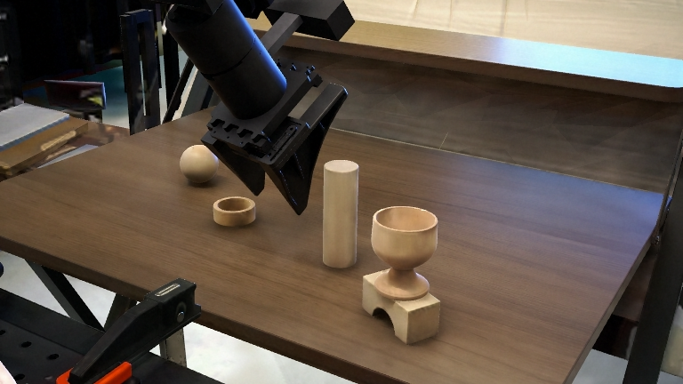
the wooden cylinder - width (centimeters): 3
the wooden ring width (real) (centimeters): 4
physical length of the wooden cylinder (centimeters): 9
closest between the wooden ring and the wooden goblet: wooden goblet
